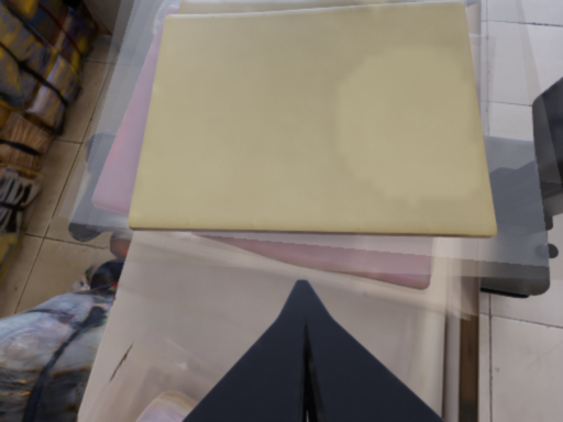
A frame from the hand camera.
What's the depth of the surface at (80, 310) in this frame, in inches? 17.7 inches, roughly.
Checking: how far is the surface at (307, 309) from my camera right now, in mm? I'd say 82 millimetres.
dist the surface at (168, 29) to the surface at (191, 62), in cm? Close to 4.7 centimetres.
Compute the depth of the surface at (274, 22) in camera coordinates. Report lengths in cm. Maybe 26.7 centimetres.
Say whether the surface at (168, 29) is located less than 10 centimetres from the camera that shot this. no
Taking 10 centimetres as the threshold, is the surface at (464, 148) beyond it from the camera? yes
